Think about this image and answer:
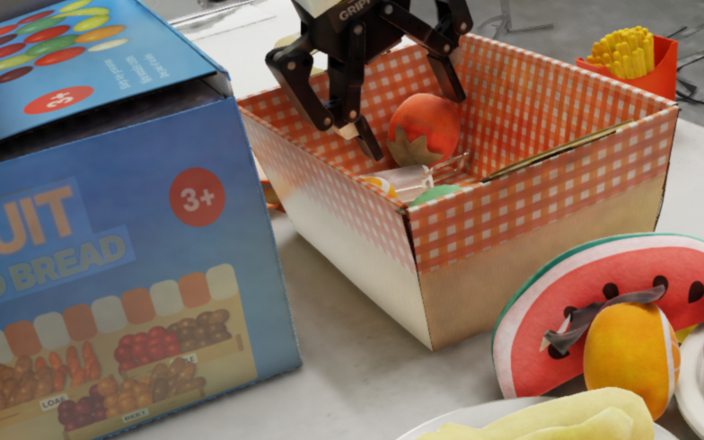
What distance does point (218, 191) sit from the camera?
582 mm

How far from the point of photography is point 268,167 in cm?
77.3

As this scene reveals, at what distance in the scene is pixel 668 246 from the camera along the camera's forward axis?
1.823 ft

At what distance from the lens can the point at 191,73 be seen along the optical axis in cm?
56.7

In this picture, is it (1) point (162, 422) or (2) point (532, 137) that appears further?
(2) point (532, 137)

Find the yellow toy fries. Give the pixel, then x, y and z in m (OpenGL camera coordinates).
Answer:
(632, 58), at (0.204, 0.117, -0.810)

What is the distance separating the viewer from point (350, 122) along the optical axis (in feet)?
2.483

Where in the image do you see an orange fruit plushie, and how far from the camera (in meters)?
[631,333], 0.506 meters

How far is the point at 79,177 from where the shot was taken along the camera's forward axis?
0.553 metres

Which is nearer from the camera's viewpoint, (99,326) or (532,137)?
(99,326)

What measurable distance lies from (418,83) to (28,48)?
0.283 metres

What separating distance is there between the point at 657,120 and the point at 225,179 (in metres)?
0.236

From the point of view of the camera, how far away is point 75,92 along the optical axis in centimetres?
57.3

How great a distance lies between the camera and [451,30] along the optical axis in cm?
77.4

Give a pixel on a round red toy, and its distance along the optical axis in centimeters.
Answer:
[435, 121], 78.8 centimeters

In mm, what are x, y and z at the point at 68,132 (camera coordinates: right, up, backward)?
(-141, 44, -566)

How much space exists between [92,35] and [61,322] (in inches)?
7.65

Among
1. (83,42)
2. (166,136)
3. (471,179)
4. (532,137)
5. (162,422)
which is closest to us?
(166,136)

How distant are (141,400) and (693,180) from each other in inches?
15.65

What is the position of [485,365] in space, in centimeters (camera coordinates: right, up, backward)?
(7.1, -7.8, -60.2)
